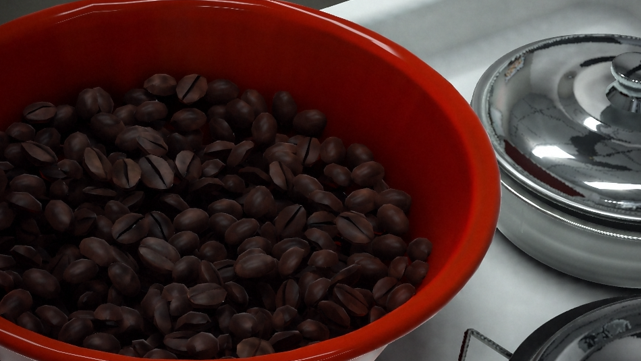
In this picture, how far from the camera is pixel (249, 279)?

roughly 53 centimetres

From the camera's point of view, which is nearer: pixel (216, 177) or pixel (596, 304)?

pixel (596, 304)

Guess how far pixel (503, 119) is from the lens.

roughly 55 centimetres

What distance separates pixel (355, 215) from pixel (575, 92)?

roughly 9 centimetres

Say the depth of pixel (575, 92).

roughly 56 centimetres

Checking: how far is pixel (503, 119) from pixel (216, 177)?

roughly 9 centimetres

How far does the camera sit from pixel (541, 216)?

roughly 54 centimetres

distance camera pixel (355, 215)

roughly 52 centimetres

